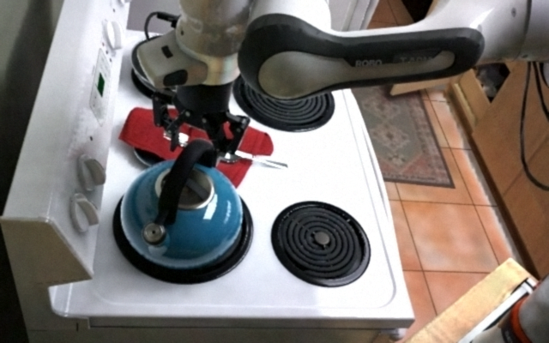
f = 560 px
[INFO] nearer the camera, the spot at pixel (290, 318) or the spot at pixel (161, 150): the spot at pixel (290, 318)
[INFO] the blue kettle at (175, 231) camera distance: 34.1 inches
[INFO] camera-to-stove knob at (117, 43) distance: 40.2 inches
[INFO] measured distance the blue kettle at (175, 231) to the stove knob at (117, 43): 15.2 inches
